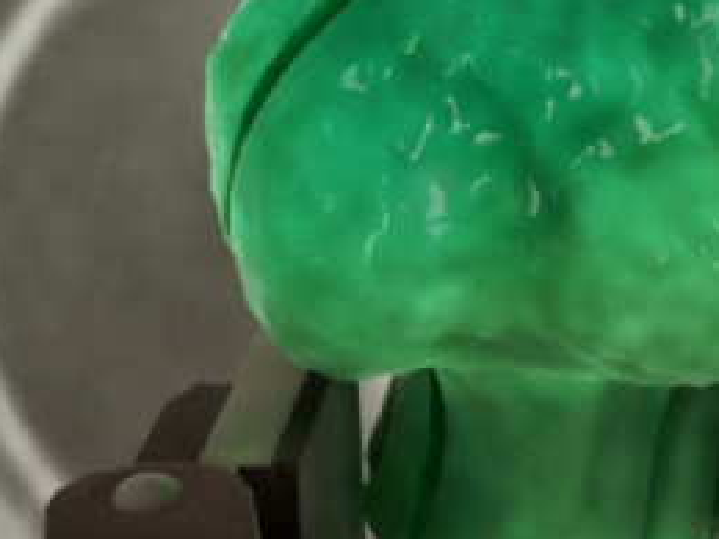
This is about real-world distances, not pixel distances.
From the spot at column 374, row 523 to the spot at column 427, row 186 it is 4.5 cm.
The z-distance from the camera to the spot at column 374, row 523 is 18.4 cm.
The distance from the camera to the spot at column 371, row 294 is 14.7 cm.
